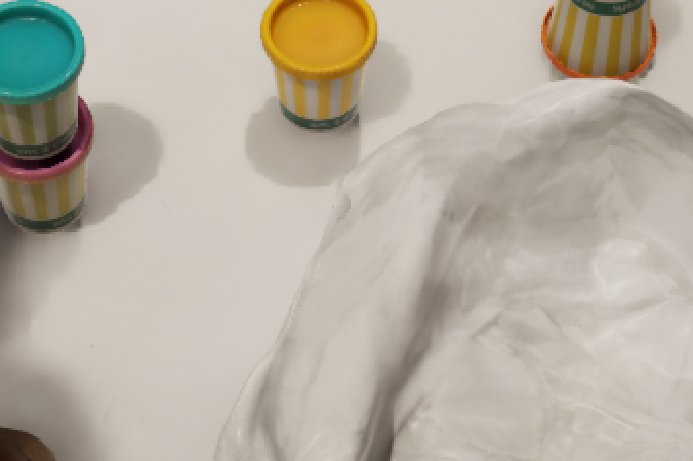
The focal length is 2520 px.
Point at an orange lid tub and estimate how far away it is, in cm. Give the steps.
Location: (318, 99)
Opposite edges: (277, 97), (360, 97)
Apparent size = 360 - 277 = 83 px
Physical size: about 3.7 cm
Depth = focal length * physical size / apparent size = 2520 * 3.7 / 83 = 112.3 cm
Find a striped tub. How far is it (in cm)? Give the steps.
Location: (616, 37)
Opposite edges: (556, 2), (651, 7)
Apparent size = sqrt((651 - 556)^2 + (7 - 2)^2) = 95 px
Physical size: about 4.2 cm
Depth = focal length * physical size / apparent size = 2520 * 4.2 / 95 = 111.4 cm
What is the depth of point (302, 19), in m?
1.112
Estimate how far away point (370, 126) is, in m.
1.133
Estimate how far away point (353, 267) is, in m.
1.003
